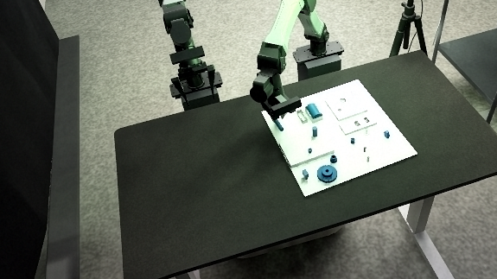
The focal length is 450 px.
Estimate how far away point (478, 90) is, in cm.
236.7
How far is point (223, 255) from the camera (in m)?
1.219
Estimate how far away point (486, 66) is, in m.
2.460
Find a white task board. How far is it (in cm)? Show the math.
Location: (344, 122)
Edge pixels: (283, 154), (387, 115)
Size in pixels = √((387 - 283)² + (154 - 115)²) = 111 px
Real size ≈ 38.6 cm
Distance from the camera = focal length × real size / size in pixels = 450 × 38.6 / 111 = 156.5 cm
